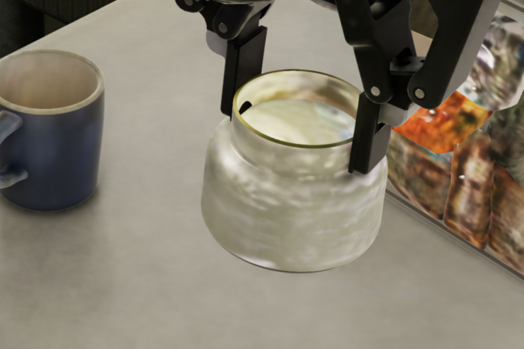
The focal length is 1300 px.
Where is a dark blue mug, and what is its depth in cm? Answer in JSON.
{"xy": [25, 155], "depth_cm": 65.4}
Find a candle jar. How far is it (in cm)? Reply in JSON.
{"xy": [298, 221], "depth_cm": 53.2}
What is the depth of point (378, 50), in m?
0.50
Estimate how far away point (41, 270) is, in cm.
64.2
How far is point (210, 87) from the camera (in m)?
0.79
